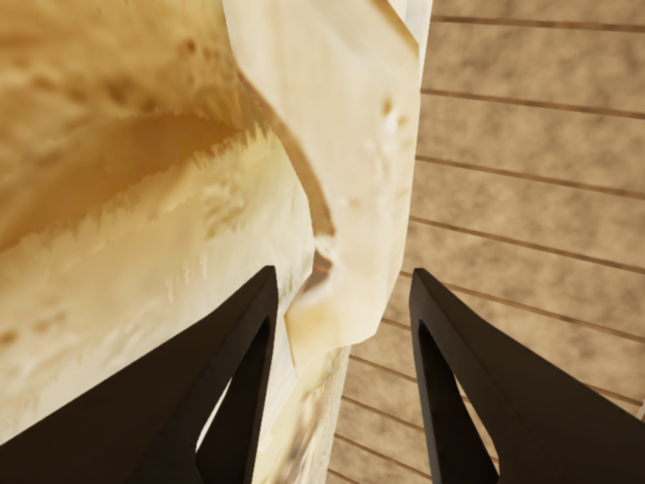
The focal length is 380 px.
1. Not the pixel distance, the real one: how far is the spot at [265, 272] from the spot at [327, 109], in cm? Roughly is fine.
That's roughly 5 centimeters.
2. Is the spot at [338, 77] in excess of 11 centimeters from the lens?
Nope
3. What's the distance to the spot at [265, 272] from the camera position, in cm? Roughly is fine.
10 centimeters or so.
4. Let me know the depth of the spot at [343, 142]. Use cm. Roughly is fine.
The depth is 8 centimeters.
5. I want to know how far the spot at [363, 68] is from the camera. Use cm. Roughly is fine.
About 7 centimeters.
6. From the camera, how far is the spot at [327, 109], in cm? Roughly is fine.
It's 8 centimeters away.
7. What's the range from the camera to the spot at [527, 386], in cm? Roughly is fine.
About 6 centimeters from the camera.
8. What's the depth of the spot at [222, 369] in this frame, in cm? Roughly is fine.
That's 7 centimeters.
